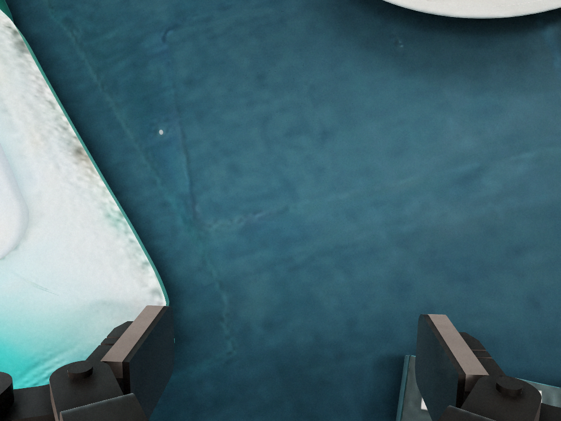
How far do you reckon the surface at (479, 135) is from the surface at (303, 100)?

79 mm

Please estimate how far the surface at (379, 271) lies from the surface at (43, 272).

129 mm

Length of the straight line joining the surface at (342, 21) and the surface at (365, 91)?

38 mm

